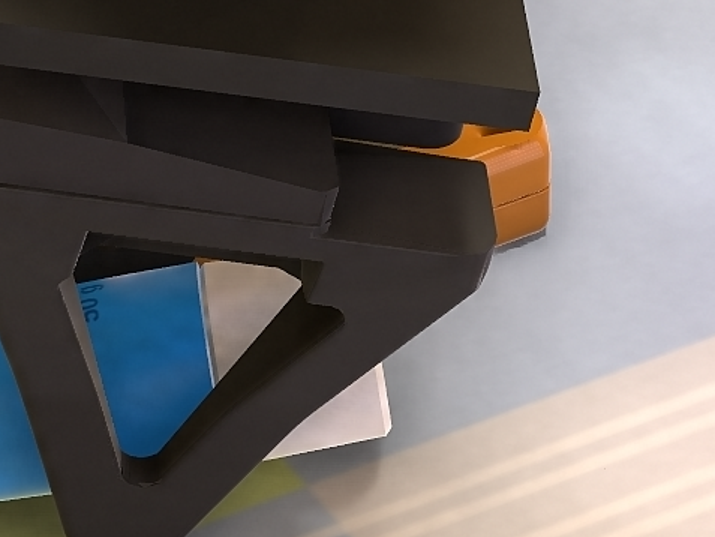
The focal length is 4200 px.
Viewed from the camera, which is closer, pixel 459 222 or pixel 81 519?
pixel 459 222

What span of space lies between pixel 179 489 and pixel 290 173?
6.6 centimetres

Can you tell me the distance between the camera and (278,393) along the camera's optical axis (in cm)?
54.0

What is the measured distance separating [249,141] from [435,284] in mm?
29

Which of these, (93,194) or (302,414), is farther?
(302,414)

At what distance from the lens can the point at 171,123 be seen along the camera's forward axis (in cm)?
51.0

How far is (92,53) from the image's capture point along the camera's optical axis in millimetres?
483

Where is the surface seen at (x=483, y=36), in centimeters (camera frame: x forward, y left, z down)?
(49.8, -1.5, -2.7)

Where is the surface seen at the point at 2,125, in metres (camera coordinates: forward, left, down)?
(0.497, 0.042, -0.017)

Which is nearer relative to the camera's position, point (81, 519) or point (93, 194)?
point (93, 194)

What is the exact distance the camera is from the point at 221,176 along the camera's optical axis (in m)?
0.503

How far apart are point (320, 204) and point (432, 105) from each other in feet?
0.077

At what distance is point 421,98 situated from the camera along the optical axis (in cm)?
49.1

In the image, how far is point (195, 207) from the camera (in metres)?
0.506

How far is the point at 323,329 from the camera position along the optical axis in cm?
52.9

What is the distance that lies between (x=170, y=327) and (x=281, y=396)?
0.031 m

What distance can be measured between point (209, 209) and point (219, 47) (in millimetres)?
28

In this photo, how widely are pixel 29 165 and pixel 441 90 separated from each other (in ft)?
0.166

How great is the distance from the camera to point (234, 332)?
1.855ft

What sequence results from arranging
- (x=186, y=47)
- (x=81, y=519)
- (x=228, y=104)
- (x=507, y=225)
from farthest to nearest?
(x=507, y=225)
(x=81, y=519)
(x=228, y=104)
(x=186, y=47)

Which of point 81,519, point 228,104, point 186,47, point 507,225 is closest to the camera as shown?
point 186,47

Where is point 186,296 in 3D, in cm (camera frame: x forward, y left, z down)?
(56.9, 2.3, 0.4)

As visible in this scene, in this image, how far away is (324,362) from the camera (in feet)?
1.748
